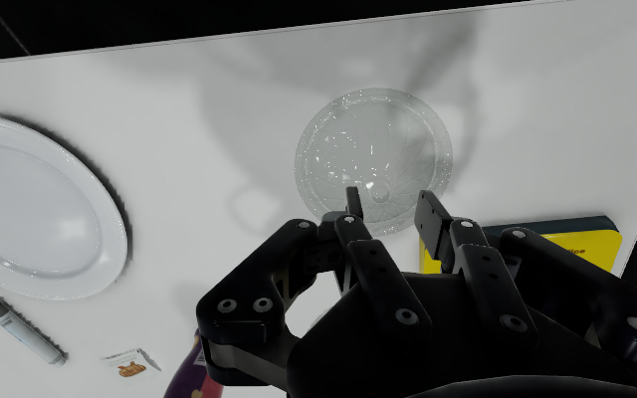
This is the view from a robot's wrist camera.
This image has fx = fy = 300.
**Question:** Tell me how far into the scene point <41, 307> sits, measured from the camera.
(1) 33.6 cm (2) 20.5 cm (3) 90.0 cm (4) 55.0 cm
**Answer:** (1)

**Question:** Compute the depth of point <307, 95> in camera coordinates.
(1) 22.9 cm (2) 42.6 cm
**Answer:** (1)

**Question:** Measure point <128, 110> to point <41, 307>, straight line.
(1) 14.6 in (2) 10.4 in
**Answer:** (2)

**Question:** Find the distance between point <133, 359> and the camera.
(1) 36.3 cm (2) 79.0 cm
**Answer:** (1)

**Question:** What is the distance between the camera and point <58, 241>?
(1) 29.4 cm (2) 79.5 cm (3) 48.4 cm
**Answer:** (1)

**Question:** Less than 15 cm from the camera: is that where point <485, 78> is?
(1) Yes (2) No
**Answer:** (2)

